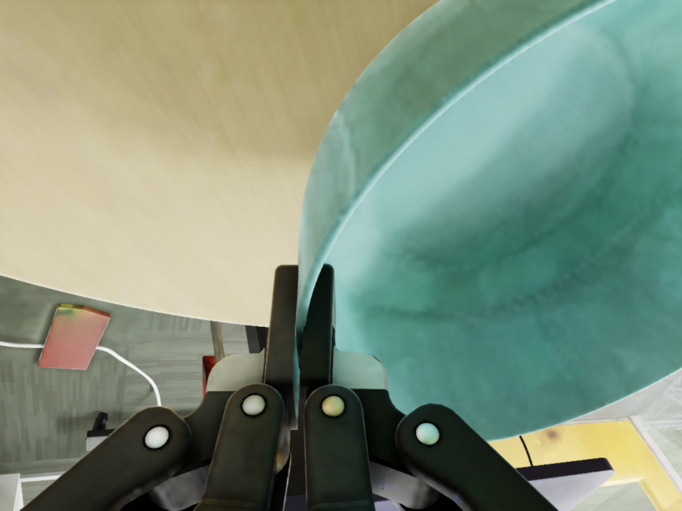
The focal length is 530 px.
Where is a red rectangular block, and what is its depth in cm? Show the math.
Position in the image: (86, 332)
Endpoints: (48, 331), (95, 348)
Size in pixels = sqrt((95 - 48)^2 + (348 - 331)^2) = 50 px
Physical size: about 11.7 cm
Depth = focal length * physical size / size in pixels = 530 * 11.7 / 50 = 124.0 cm
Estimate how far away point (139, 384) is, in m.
1.475
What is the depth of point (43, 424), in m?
1.487
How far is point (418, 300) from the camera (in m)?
0.216
